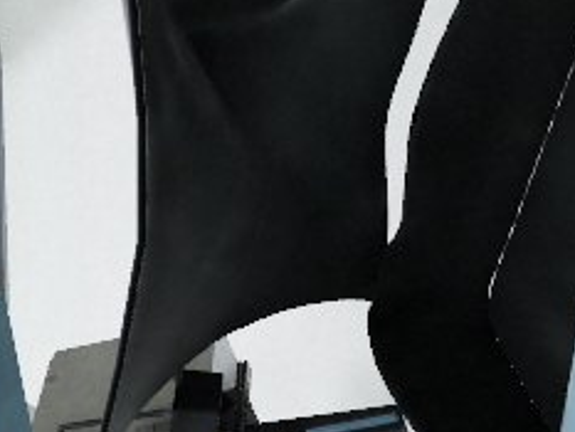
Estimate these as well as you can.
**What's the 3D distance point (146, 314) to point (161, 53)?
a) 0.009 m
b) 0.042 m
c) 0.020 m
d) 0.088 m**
d) 0.088 m

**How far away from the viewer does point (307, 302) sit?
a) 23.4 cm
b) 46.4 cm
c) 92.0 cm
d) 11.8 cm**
b) 46.4 cm

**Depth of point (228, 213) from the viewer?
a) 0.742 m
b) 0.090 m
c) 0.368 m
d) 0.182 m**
c) 0.368 m

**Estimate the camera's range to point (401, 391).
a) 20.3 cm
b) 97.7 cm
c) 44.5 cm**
c) 44.5 cm

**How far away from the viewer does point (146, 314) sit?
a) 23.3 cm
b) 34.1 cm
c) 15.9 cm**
b) 34.1 cm

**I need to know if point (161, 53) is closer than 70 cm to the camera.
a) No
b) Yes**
b) Yes

